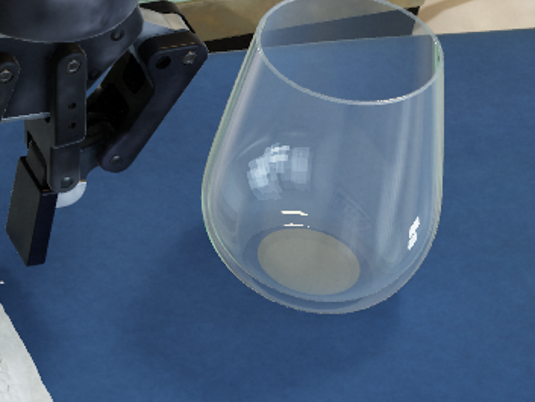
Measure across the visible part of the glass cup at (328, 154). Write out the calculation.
Physical size ≈ 8.5 cm
Edge pixels: (209, 154), (443, 154)
Apparent size = 443 − 209 = 234 px
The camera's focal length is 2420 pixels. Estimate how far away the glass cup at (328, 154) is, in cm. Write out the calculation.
Distance from the camera = focal length × physical size ÷ apparent size = 2420 × 8.5 ÷ 234 = 87.9 cm
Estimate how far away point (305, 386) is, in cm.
87.6
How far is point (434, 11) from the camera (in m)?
1.425
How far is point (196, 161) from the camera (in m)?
0.974
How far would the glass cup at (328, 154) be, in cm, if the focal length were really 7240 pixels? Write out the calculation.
Distance from the camera = focal length × physical size ÷ apparent size = 7240 × 8.5 ÷ 234 = 263.0 cm
